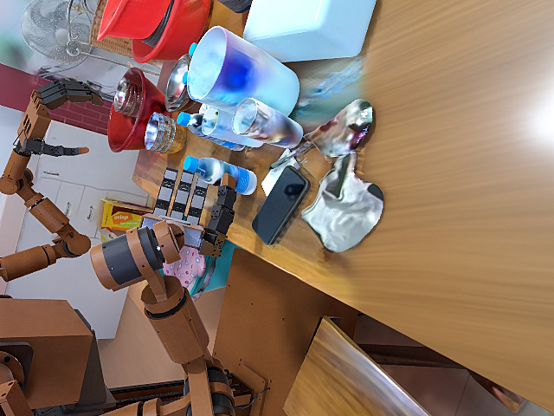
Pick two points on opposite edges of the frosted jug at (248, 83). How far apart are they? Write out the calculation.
Real size ≈ 23.9 cm
Edges: (193, 56), (294, 106)
Size in pixels = sqrt((294 - 193)^2 + (106 - 56)^2) = 113 px
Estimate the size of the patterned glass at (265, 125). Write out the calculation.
Real size ≈ 14.6 cm
Edges: (234, 110), (298, 142)
Size in pixels = sqrt((298 - 234)^2 + (142 - 110)^2) = 72 px
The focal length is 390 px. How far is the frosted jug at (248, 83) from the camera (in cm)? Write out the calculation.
Distance from the camera = focal length * real size / size in pixels = 390 * 23.9 / 113 = 82.5 cm
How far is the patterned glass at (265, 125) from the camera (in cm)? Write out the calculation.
Distance from the camera = focal length * real size / size in pixels = 390 * 14.6 / 72 = 79.1 cm
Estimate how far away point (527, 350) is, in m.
0.446
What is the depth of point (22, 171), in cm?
121.1
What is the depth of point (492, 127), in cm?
52.0
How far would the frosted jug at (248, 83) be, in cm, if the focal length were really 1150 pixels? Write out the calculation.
Distance from the camera = focal length * real size / size in pixels = 1150 * 23.9 / 113 = 243.2 cm
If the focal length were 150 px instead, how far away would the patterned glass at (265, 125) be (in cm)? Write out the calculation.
Distance from the camera = focal length * real size / size in pixels = 150 * 14.6 / 72 = 30.4 cm
